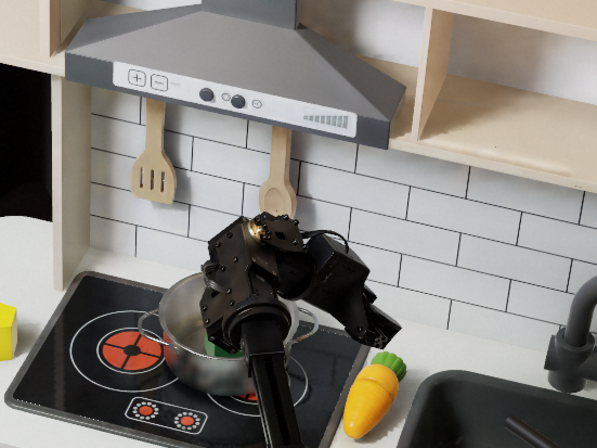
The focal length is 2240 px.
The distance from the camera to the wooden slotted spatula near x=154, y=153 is 1.9 meters.
